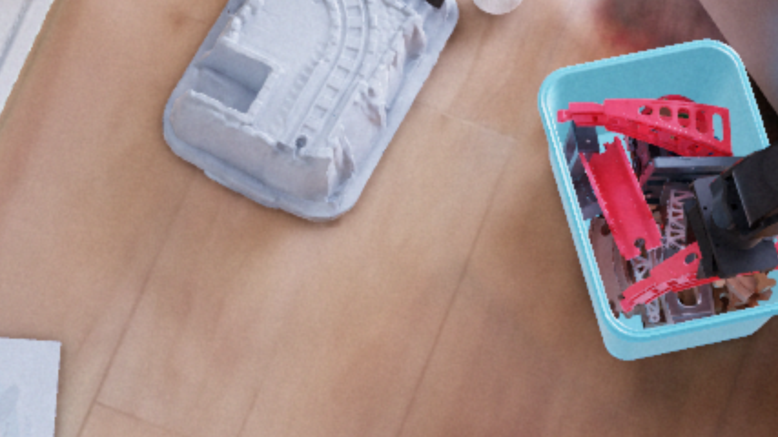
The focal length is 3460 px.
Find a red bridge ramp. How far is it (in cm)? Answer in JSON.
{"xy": [653, 288], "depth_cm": 348.3}
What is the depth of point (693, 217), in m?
3.404
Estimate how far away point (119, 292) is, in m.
3.637
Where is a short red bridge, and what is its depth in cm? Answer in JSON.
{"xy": [622, 184], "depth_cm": 362.2}
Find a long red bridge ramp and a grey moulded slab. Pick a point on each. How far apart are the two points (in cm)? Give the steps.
Long red bridge ramp: pixel (620, 121), depth ~ 360.8 cm
Grey moulded slab: pixel (255, 79), depth ~ 369.9 cm
Gap in the image plane ~ 38.2 cm
Depth gap = 369.9 - 360.8 = 9.1 cm
Distance = sqrt(gap in the image plane**2 + depth gap**2) = sqrt(38.2**2 + 9.1**2) = 39.3 cm
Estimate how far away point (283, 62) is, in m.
3.672
